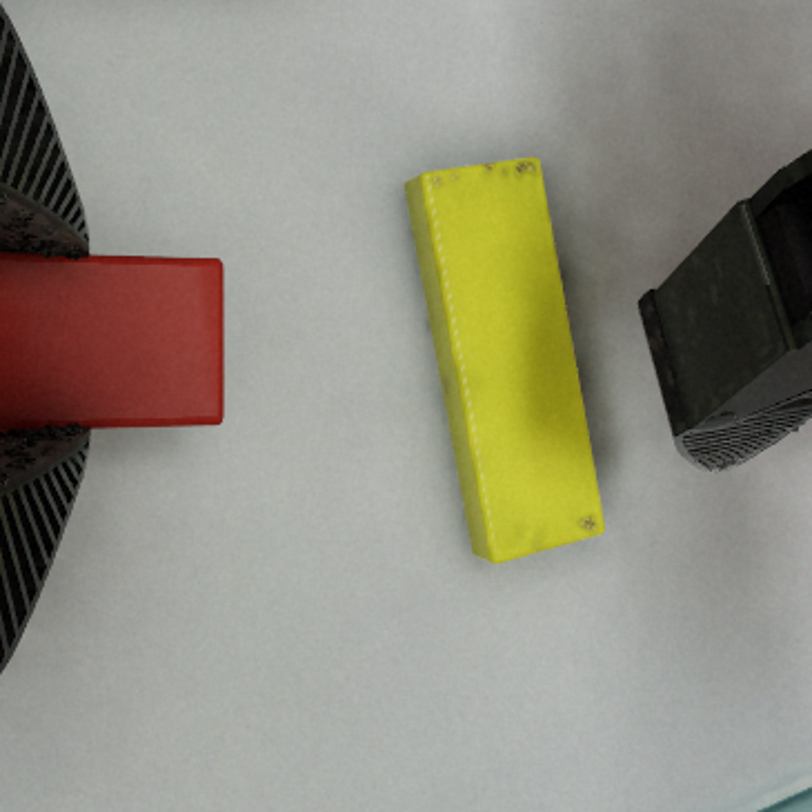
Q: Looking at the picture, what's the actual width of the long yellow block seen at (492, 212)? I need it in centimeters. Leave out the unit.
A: 3.3
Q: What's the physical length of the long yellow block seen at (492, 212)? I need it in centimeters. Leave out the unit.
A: 9.1
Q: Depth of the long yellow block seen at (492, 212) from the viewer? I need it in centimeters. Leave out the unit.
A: 26.2
